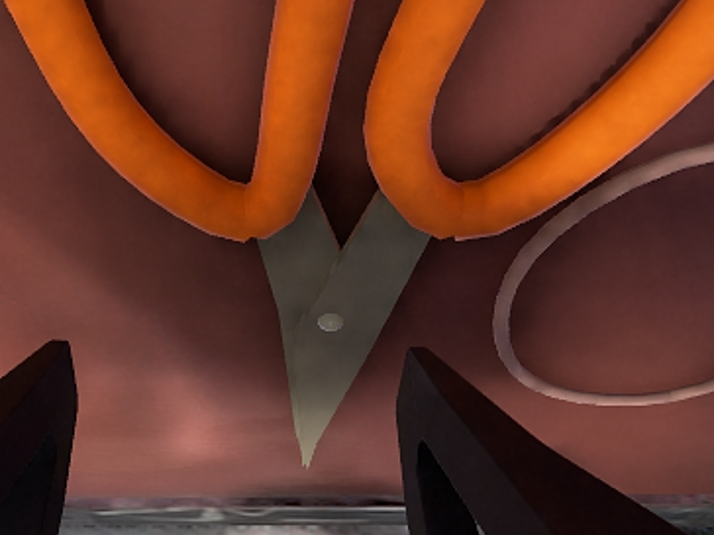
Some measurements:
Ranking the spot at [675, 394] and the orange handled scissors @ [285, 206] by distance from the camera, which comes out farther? The spot at [675, 394]
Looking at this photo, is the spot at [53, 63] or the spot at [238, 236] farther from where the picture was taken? The spot at [238, 236]
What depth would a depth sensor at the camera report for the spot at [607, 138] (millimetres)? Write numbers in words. One hundred five millimetres
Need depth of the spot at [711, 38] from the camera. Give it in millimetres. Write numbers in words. Ninety-four millimetres
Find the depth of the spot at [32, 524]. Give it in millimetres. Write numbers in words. Ninety-three millimetres
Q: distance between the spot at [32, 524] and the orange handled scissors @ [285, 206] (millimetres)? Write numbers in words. Fifty-eight millimetres
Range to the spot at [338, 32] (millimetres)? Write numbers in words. Eighty-eight millimetres
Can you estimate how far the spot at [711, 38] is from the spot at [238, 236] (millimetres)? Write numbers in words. Sixty-six millimetres
